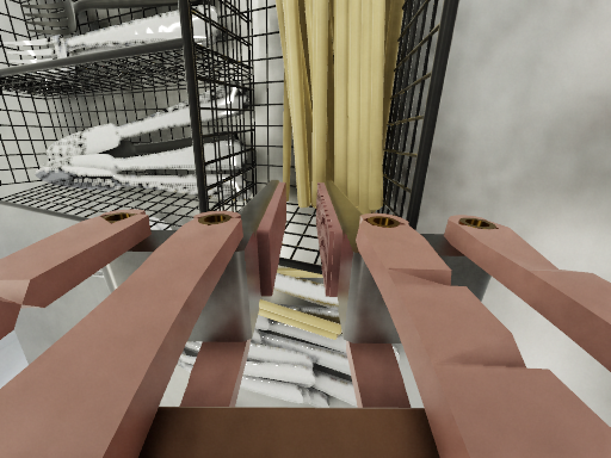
| lens-to-tan chopstick at (366, 26) distance | 9 cm |
| spatial distance the tan chopstick at (366, 26) to the silver knife at (159, 162) | 15 cm |
| closer to camera (the black wire cutlery basket at (140, 50) vs the silver utensil at (273, 388)) | the black wire cutlery basket |
| deeper of the spot at (599, 79) and the spot at (88, 43) | the spot at (88, 43) |
| the silver knife at (159, 162) depth from viewpoint | 16 cm |
| depth of the spot at (574, 38) | 9 cm |
| the spot at (455, 54) depth estimate | 10 cm |
| the spot at (347, 119) distance to camera | 10 cm |
